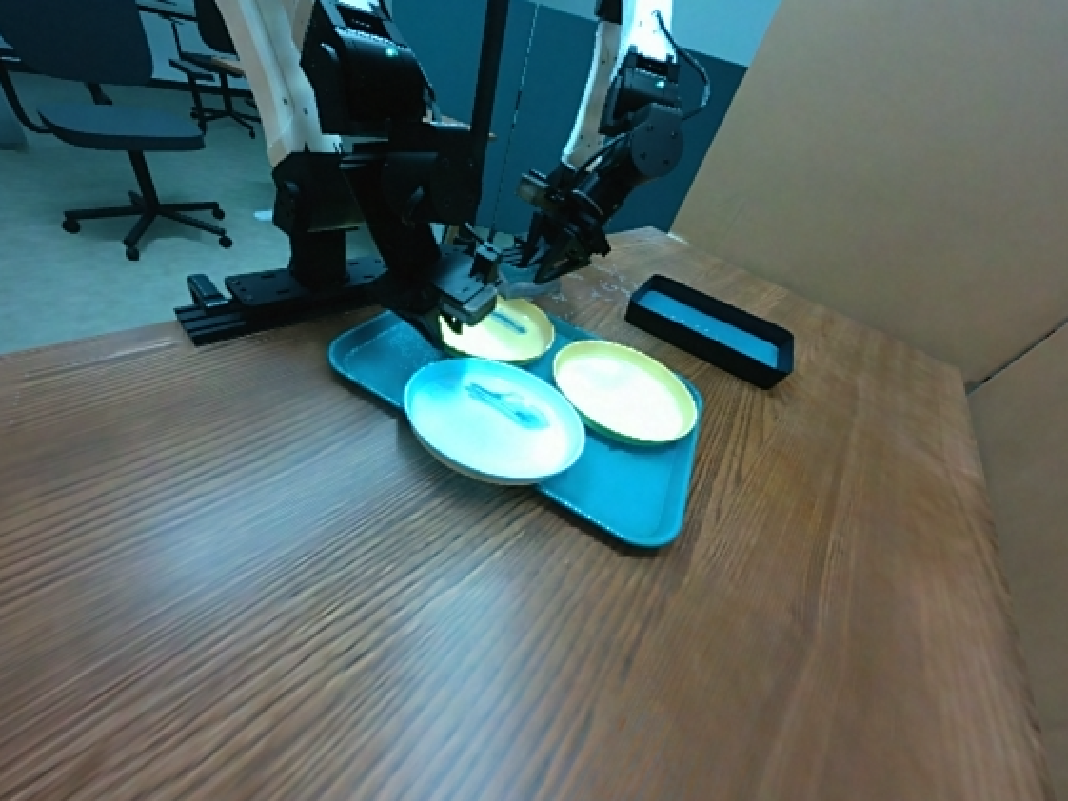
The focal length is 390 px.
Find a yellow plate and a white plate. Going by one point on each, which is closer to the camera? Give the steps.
Yellow plate: at (610, 406), depth ≈ 48.2 cm
White plate: at (465, 434), depth ≈ 37.5 cm
Comparison: 37.5 < 48.2
Closer: white plate
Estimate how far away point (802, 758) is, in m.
0.26
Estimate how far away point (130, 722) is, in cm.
20.4
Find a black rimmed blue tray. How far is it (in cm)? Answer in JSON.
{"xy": [724, 333], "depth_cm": 71.1}
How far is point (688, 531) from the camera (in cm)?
37.4
